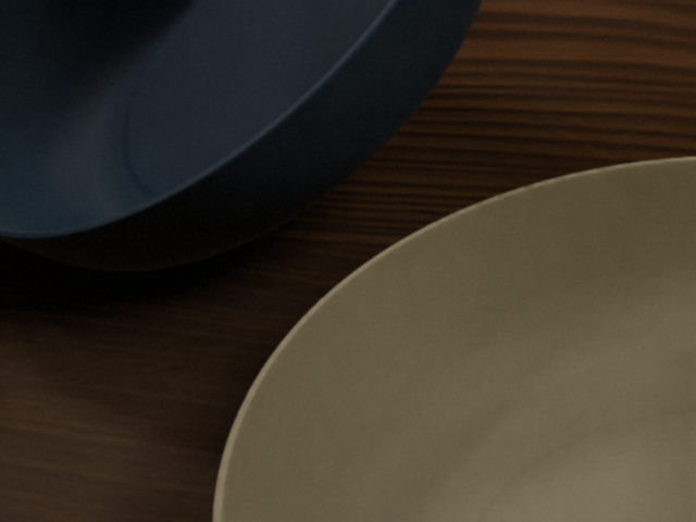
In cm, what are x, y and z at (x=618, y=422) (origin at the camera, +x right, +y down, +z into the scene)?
(6.5, 3.9, 35.4)

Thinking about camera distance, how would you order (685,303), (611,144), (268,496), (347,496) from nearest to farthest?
(268,496), (347,496), (685,303), (611,144)

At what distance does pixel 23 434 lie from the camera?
39.0cm

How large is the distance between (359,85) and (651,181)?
0.249ft

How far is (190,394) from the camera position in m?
0.393

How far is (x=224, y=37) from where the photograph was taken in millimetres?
485

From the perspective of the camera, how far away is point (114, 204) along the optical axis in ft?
1.527

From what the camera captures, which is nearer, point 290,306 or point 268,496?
point 268,496

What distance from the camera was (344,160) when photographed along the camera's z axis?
38.3 centimetres

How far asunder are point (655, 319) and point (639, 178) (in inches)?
1.43

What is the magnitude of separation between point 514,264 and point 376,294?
0.040 m

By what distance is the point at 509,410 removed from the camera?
14.16 inches

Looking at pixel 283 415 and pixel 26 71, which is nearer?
pixel 283 415

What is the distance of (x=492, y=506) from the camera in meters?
0.338

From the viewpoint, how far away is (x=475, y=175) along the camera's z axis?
1.494 feet

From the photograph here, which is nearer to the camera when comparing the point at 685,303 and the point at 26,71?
the point at 685,303

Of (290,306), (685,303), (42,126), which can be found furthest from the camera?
(42,126)

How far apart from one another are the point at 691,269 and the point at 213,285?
0.139m

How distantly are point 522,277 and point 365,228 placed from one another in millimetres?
86

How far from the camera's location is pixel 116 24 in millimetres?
521

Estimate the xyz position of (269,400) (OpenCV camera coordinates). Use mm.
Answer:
(-17, 30, 318)

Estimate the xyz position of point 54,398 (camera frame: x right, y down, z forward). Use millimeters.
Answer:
(-79, 37, 399)

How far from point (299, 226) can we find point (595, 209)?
11.3 centimetres
